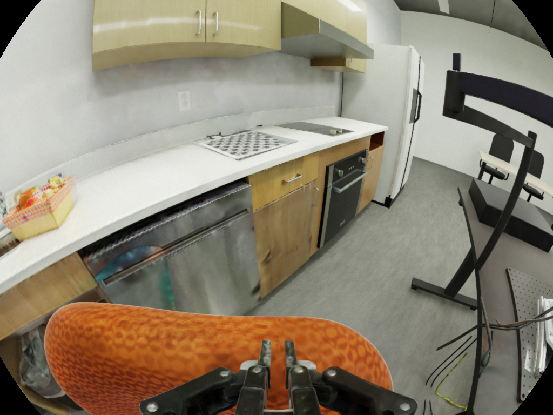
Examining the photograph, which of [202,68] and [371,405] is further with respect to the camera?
[202,68]

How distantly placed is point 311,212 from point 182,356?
1.107m

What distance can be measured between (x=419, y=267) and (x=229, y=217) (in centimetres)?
152.0

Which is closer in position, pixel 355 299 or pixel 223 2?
pixel 223 2

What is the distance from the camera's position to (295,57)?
1451 millimetres

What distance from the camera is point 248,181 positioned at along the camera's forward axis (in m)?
0.779

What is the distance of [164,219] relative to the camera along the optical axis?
569mm

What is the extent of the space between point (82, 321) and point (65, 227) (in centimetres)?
48.9

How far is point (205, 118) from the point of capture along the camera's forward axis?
1163mm

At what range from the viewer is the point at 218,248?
75.0 centimetres

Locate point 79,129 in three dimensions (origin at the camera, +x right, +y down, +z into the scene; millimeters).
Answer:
(-919, -363, 662)

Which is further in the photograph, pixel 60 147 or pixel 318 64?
pixel 318 64

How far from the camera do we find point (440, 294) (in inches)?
42.60

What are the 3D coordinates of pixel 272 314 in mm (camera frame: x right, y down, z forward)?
(-21, 627, 1167)

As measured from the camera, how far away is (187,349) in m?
0.151

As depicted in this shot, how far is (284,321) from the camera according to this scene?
7.48 inches

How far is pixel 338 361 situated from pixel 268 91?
1.601 meters
